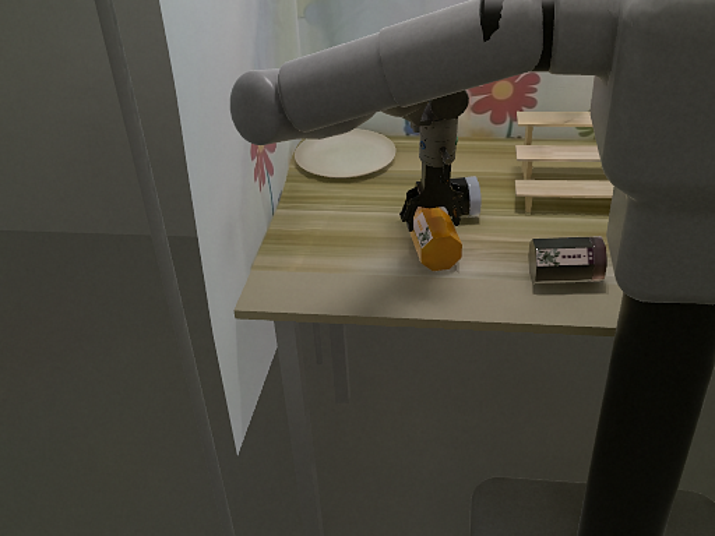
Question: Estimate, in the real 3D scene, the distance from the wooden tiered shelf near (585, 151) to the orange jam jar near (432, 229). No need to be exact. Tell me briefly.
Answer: Around 37 cm, point to point.

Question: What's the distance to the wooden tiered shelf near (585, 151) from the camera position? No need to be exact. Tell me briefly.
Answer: It's 148 cm away.

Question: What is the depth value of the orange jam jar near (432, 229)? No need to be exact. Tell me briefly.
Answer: Somewhere near 132 cm.

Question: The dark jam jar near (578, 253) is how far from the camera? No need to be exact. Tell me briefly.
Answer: Roughly 126 cm.

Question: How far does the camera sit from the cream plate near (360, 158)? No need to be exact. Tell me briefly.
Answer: 167 cm.

